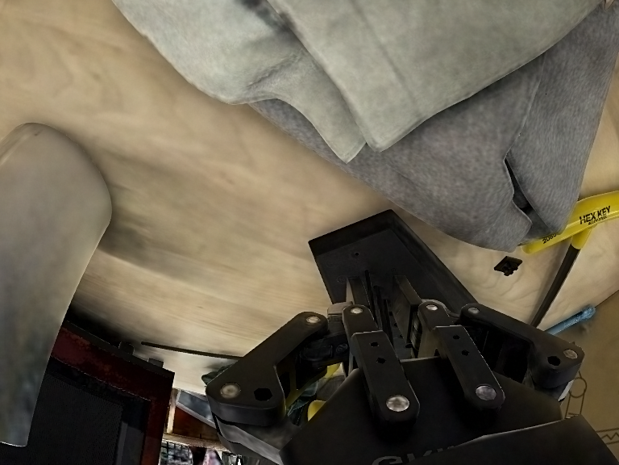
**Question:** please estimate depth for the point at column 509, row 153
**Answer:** approximately 10.0 centimeters

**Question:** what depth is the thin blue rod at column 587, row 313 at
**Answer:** approximately 29.6 centimeters

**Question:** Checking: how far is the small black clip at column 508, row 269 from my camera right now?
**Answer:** approximately 21.6 centimeters

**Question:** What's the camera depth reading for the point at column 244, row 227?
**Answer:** approximately 18.5 centimeters

